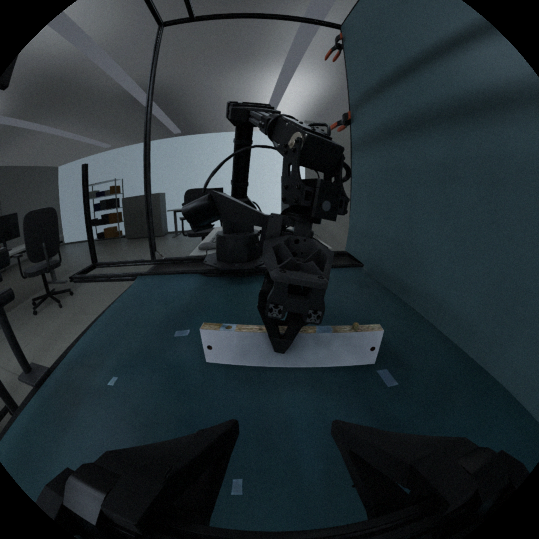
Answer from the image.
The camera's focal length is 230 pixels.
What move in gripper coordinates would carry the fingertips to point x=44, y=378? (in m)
Go 0.359 m left, 0.081 m down and 0.098 m forward.
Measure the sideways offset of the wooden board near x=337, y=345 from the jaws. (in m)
Probably 0.071 m right.
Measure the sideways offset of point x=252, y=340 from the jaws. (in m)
Probably 0.028 m left.
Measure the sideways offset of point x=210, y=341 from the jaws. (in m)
Probably 0.081 m left.
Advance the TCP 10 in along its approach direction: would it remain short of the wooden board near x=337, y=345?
No
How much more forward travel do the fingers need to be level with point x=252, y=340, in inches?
Approx. 6.0 in.
